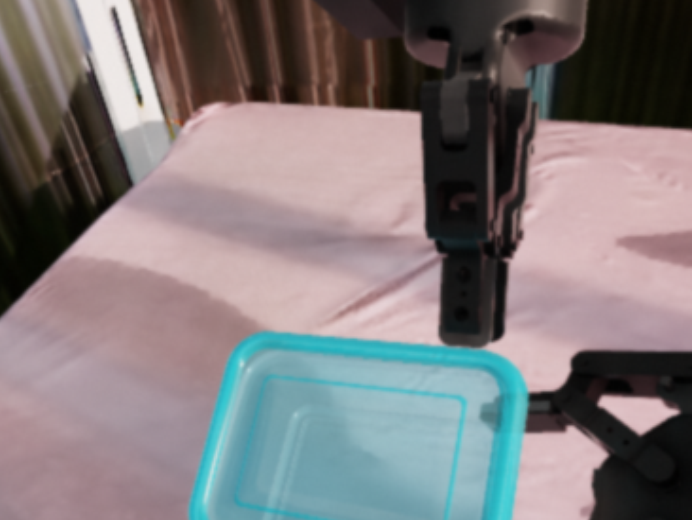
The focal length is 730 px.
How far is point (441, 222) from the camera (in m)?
0.28
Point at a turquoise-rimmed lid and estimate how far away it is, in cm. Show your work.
Position in the image: (369, 449)
Edge pixels: (204, 442), (516, 487)
Apparent size = sqrt((516 - 204)^2 + (487 - 442)^2) = 315 px
True size: about 14.2 cm
Depth = focal length * true size / apparent size = 730 * 14.2 / 315 = 32.9 cm
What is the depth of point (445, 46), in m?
0.31
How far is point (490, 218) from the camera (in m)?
0.28
